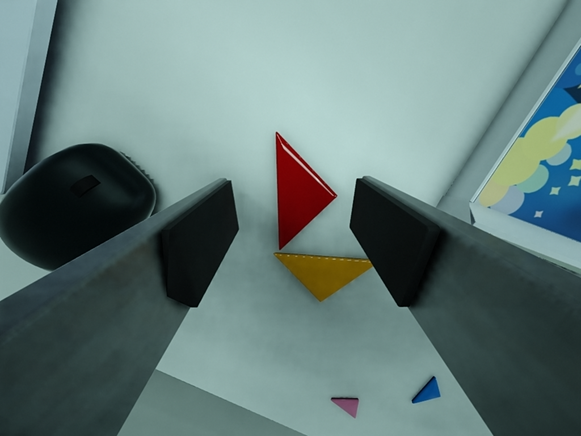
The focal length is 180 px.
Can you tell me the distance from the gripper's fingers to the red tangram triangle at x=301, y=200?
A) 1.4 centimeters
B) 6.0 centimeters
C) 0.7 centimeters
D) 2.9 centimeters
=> D
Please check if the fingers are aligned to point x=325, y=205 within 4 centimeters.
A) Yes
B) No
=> A
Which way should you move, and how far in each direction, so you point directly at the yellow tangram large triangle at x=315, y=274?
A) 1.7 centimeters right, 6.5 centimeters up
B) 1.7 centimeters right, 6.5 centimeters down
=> B
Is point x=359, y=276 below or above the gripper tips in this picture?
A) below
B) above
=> A
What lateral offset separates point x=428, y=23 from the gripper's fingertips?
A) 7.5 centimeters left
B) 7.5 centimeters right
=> B
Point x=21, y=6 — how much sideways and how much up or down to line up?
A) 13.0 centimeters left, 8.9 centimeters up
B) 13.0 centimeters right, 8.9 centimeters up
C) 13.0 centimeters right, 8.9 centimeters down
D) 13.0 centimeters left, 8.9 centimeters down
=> A
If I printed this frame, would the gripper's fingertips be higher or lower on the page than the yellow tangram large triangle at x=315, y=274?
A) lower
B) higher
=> B
